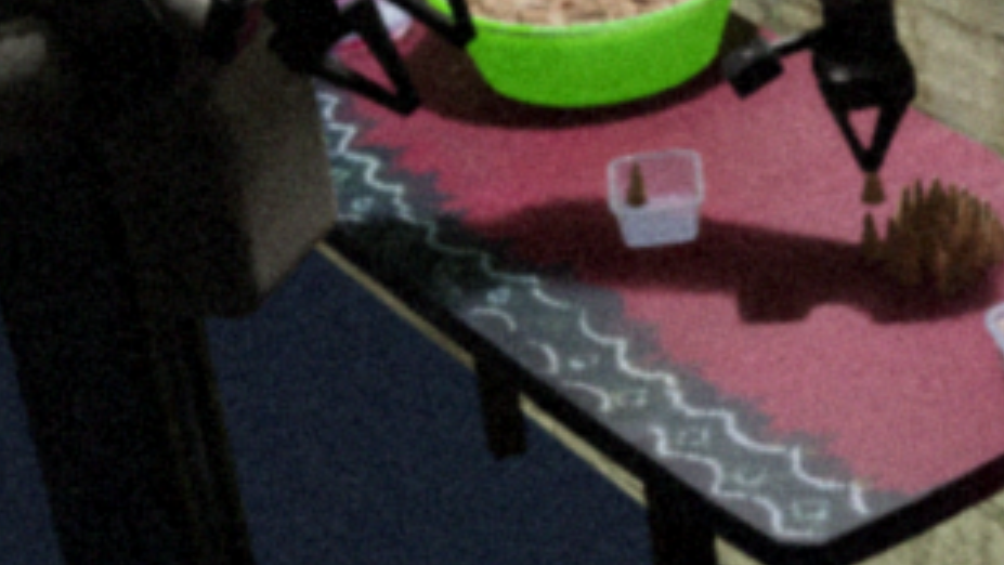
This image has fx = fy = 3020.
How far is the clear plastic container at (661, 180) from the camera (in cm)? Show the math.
True size ~ 8.2 cm
Edge pixels: (607, 204), (704, 193)
Size in pixels = sqrt((704 - 607)**2 + (204 - 193)**2) = 98 px
Depth = focal length * true size / size in pixels = 3020 * 8.2 / 98 = 252.7 cm
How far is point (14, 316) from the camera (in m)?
2.236
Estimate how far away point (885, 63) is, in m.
2.344
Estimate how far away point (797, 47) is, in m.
2.347
